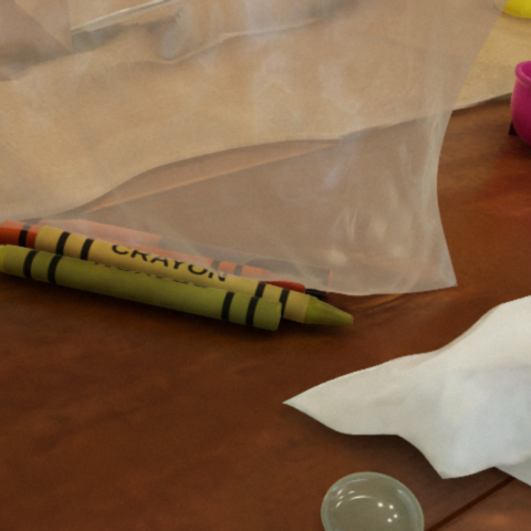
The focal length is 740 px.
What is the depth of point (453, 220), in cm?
27.3
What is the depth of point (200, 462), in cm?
15.4
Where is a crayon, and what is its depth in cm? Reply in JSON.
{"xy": [56, 241], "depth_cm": 19.6}
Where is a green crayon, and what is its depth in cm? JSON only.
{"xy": [92, 279], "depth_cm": 19.2}
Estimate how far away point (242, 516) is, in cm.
14.5
